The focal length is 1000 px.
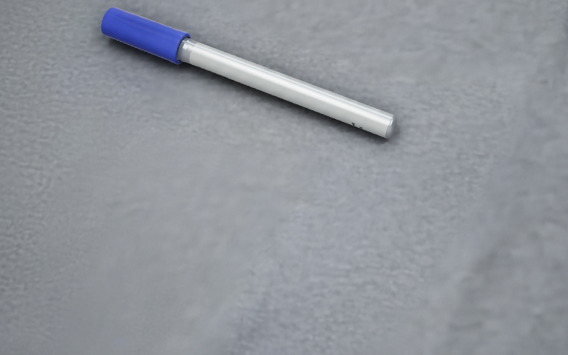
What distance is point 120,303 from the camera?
0.471 meters

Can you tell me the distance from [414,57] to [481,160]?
66mm

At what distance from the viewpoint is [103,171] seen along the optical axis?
0.501 metres

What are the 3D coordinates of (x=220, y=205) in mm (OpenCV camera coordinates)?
(-31, 14, 487)

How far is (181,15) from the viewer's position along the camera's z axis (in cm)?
53.6

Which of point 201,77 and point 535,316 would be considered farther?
point 201,77

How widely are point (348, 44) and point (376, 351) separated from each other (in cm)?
16.2

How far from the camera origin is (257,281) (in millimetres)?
468

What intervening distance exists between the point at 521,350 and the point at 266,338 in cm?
11.4

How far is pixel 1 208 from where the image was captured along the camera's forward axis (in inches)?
19.64

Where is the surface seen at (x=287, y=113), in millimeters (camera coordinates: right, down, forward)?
(2, -32, 504)

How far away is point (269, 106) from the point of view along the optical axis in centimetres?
50.7

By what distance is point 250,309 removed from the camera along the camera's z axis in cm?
46.3

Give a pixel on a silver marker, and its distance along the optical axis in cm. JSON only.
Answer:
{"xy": [313, 94], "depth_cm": 49.2}

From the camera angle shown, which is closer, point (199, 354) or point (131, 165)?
point (199, 354)

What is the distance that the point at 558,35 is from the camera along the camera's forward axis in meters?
0.504

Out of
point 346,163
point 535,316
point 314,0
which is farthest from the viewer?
point 314,0

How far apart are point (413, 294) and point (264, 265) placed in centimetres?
7.1
